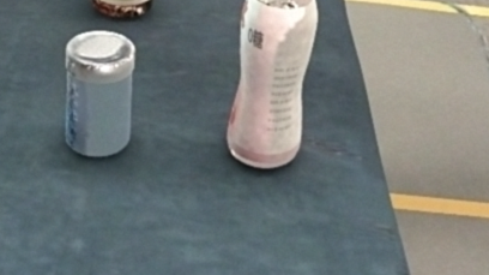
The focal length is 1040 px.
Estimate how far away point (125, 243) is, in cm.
82.7
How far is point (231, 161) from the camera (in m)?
0.932
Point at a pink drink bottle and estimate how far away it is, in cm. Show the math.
Pixel: (277, 57)
Edge pixels: (241, 67), (304, 75)
Apparent span = sqrt((304 - 241)^2 + (75 - 67)^2) = 64 px
Real span: about 5.5 cm
Distance from the camera = focal length * real span / apparent span = 1040 * 5.5 / 64 = 89.4 cm
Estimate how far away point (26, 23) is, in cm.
108.5
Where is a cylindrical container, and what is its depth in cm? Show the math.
Pixel: (101, 121)
Edge pixels: (66, 113), (130, 115)
Apparent span = sqrt((130 - 66)^2 + (115 - 113)^2) = 64 px
Real span: about 5.5 cm
Distance from the camera = focal length * real span / apparent span = 1040 * 5.5 / 64 = 89.4 cm
